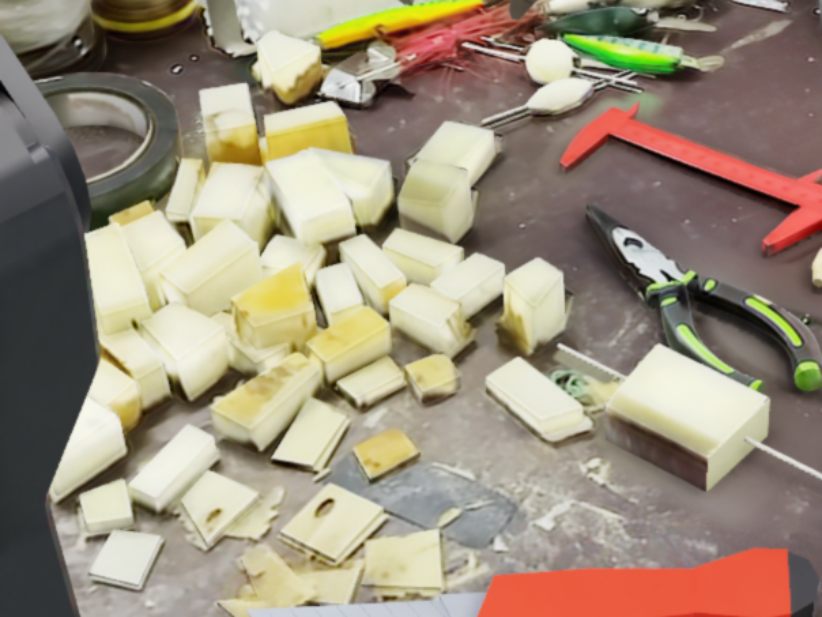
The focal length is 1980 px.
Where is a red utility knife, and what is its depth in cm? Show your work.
Location: (640, 602)
Edge pixels: (250, 616), (819, 598)
Apparent span = √((819 - 250)² + (616 - 598)²) = 569 px
True span ≈ 21.6 cm
Distance from the camera = focal length · true span / apparent span = 1980 · 21.6 / 569 = 75.2 cm
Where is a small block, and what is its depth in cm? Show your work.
Location: (253, 428)
Edge pixels: (224, 437), (310, 361)
Apparent span = √((310 - 224)² + (437 - 361)²) = 115 px
True span ≈ 5.0 cm
Distance from the camera = focal length · true span / apparent span = 1980 · 5.0 / 115 = 86.1 cm
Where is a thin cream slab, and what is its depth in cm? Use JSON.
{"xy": [309, 425], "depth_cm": 85.2}
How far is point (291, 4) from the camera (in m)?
1.10
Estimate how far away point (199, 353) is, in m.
0.87
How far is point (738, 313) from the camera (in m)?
0.90
